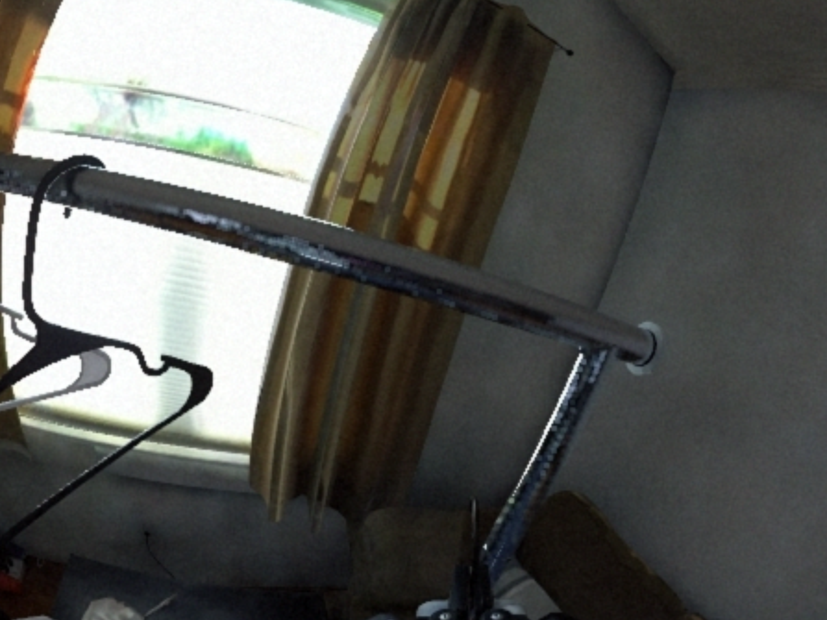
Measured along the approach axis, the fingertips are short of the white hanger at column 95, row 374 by 0.13 m.
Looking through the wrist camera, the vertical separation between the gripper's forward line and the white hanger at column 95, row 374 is 0.08 m up.
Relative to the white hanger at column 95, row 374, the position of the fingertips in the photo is lower.
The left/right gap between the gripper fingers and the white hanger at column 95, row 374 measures 0.39 m to the left.
